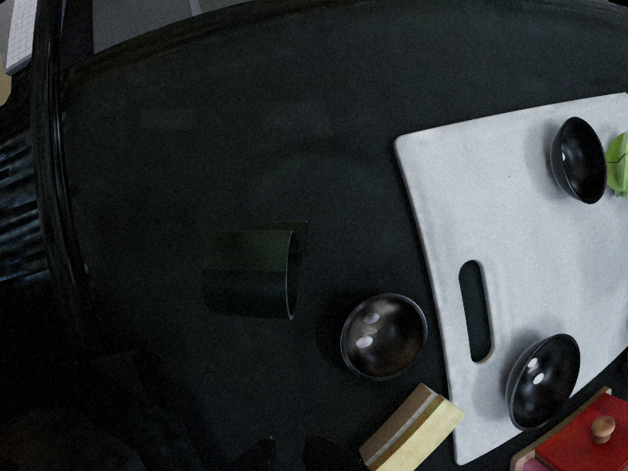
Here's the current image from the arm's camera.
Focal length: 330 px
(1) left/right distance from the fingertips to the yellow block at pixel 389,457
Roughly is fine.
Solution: 0.07 m to the right
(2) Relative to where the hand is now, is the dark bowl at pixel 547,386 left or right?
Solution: Right
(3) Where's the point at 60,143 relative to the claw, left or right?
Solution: Left
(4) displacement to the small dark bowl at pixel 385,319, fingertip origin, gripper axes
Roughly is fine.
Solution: 0.07 m to the right, then 0.03 m up, then 0.09 m forward
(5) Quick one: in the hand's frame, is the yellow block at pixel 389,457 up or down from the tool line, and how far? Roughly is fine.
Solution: 0.06 m down
